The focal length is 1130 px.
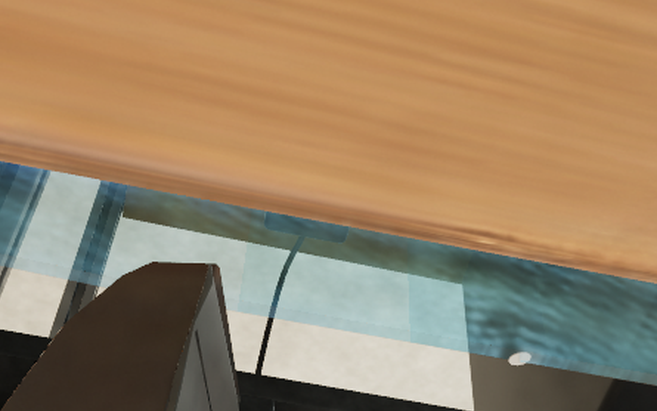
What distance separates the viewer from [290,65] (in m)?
0.205

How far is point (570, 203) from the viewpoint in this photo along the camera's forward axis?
22.1 cm

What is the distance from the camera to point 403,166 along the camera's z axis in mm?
217

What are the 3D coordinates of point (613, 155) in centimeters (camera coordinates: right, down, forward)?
(5.5, -1.0, 21.4)

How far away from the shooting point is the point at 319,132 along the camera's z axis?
21.3 centimetres

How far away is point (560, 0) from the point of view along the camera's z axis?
0.195 metres

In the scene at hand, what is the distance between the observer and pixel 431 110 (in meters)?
0.209

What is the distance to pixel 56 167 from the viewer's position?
0.223 meters

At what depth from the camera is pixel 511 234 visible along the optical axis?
226 mm

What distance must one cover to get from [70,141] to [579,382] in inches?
15.91

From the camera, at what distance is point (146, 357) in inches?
4.12

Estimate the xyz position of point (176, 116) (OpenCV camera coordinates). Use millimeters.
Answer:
(-28, -17, 212)

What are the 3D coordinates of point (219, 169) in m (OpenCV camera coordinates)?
(-0.021, -0.007, 0.219)
